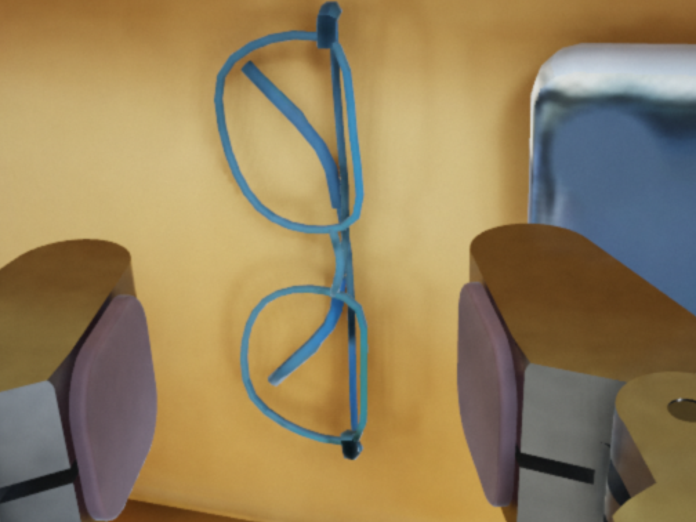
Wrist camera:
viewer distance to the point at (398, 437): 0.324 m
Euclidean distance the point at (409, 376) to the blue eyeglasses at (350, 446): 0.029 m
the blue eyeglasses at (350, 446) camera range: 0.310 m
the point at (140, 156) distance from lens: 0.302 m
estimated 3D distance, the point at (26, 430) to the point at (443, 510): 0.219 m
